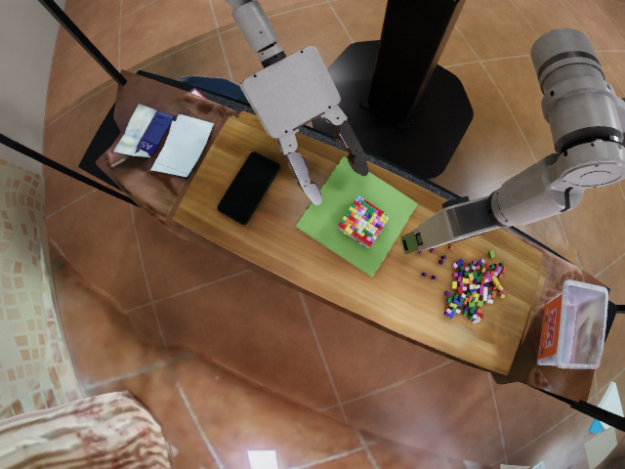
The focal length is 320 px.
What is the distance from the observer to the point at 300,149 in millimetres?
732

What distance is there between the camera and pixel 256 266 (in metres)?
0.711

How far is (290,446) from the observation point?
1.061 metres

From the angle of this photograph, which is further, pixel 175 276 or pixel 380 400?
pixel 175 276

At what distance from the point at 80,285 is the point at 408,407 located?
5.003 feet

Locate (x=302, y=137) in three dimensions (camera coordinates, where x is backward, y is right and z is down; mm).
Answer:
(-737, -25, -233)

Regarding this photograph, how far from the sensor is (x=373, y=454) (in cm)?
104.0

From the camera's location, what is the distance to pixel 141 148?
0.766 meters

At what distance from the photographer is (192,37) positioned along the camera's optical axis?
1.375 m

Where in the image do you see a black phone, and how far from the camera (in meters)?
[239, 210], 0.706 meters

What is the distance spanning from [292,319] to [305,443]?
0.511 metres

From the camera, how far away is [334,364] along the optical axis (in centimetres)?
110.8

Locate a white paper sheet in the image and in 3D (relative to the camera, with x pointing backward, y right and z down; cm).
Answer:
[181,154], at (-75.2, -33.8, -20.5)

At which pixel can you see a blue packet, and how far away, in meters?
(151, 141), 0.768 meters

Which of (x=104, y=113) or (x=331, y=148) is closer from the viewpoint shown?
(x=331, y=148)

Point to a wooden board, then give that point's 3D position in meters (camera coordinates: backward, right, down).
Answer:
[268, 227], at (-0.707, -0.099, -0.016)

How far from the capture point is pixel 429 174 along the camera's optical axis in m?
0.934

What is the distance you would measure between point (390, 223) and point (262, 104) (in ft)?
1.218

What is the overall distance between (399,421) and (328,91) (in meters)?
1.159

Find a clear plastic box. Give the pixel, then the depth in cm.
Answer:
(574, 319), 64.6 cm

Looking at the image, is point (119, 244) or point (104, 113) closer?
point (119, 244)

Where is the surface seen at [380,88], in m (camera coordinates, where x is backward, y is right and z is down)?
(-0.850, 0.199, -0.428)
